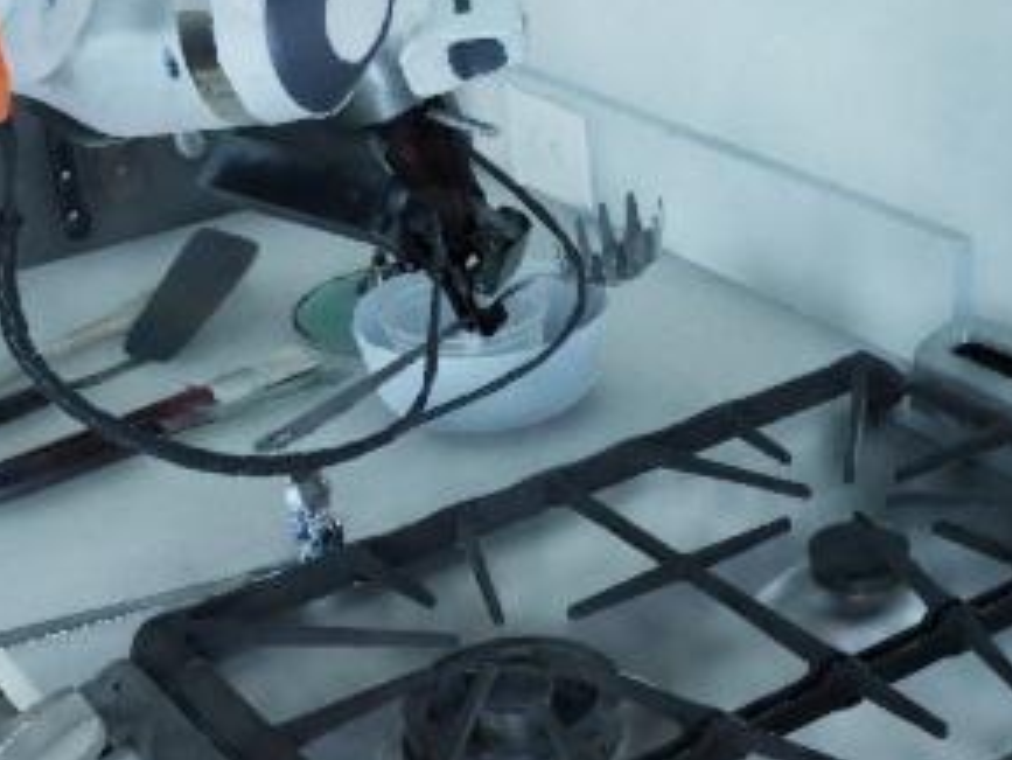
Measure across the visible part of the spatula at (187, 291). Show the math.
True size ≈ 13.9 cm
Edges: (119, 374), (235, 235)
Size in the image = √((235 - 119)² + (374 - 235)²) = 181 px
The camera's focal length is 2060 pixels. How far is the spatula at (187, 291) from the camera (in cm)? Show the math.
Depth = focal length · true size / size in the image = 2060 · 13.9 / 181 = 158.2 cm
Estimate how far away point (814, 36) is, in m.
1.445
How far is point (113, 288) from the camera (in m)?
1.649
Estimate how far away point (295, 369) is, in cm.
146.1
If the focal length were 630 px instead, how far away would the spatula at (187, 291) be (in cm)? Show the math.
Depth = focal length · true size / size in the image = 630 · 13.9 / 181 = 48.4 cm
